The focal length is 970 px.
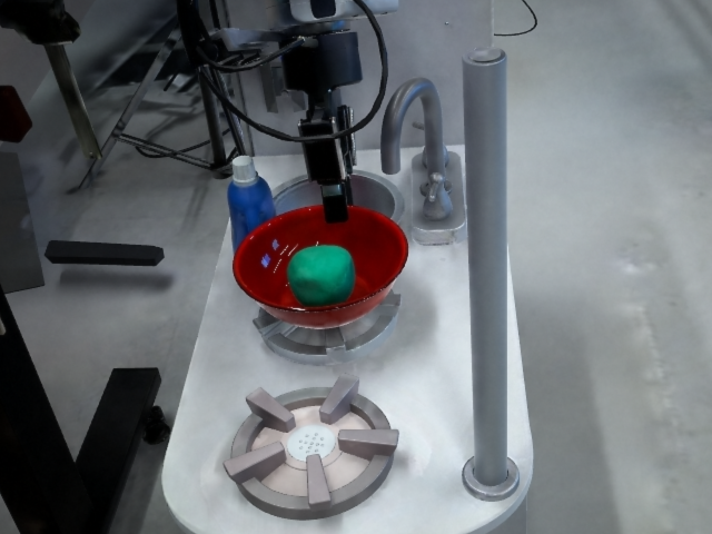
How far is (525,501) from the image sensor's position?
0.805m

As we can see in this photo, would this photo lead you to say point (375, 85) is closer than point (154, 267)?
Yes

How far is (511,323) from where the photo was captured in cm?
89.5

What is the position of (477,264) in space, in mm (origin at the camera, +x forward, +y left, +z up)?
(617, -77, 2)

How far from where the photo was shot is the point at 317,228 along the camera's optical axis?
943mm

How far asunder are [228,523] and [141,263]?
0.990 meters

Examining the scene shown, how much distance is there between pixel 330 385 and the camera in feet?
2.802

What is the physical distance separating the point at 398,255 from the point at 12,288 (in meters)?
1.076

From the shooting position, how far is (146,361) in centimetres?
155.8

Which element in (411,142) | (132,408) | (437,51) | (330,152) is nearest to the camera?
(330,152)

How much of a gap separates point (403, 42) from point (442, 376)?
417 millimetres

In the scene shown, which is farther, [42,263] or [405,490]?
[42,263]

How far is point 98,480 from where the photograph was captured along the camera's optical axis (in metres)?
1.265

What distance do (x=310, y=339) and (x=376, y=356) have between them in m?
0.064

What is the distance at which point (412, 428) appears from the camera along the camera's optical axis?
31.64 inches

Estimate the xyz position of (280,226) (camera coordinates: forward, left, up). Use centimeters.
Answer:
(93.2, 7.2, 3.9)

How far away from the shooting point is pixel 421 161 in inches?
43.24

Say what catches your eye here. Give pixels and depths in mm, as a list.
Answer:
- toy tap knob [436, 206]: 992 mm
- toy tap spout [395, 106]: 925 mm
- green plushie [330, 285]: 852 mm
